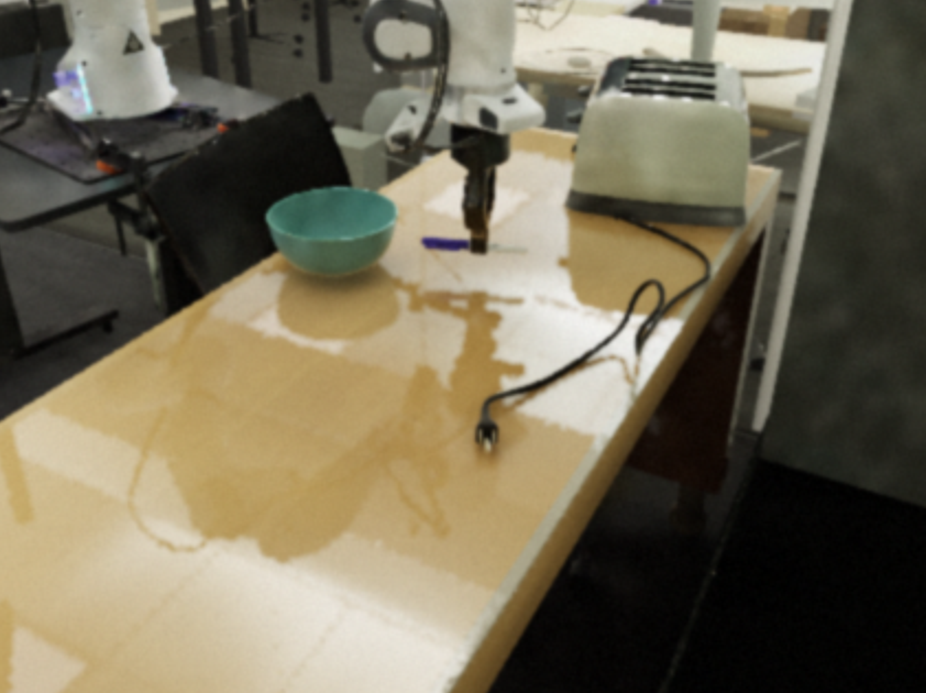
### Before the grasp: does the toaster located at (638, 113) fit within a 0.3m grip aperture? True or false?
true

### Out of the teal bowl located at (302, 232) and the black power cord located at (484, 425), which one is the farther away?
the teal bowl

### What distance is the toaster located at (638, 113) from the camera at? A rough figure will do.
1.3m

